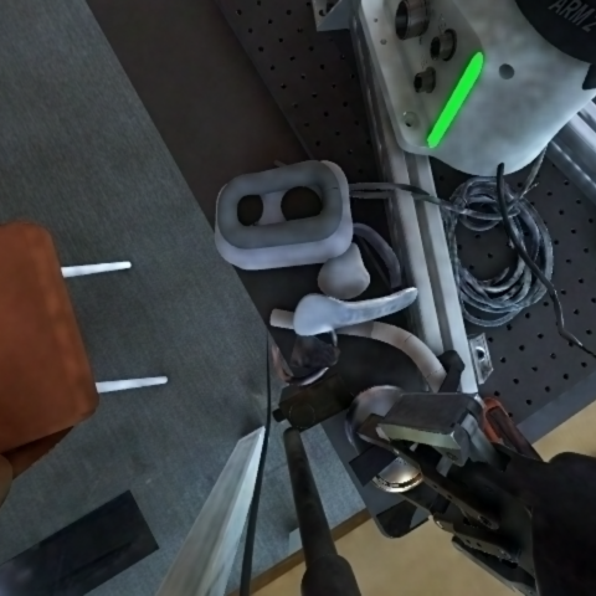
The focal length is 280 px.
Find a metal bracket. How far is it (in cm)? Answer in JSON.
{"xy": [479, 343], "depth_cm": 29.4}
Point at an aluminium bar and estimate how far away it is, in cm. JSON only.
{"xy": [594, 133], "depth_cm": 28.3}
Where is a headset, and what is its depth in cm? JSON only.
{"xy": [299, 201], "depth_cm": 23.2}
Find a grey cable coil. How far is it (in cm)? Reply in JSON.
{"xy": [481, 183], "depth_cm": 29.8}
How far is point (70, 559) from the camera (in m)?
1.011
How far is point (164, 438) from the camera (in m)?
1.065
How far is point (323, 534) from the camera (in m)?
0.132
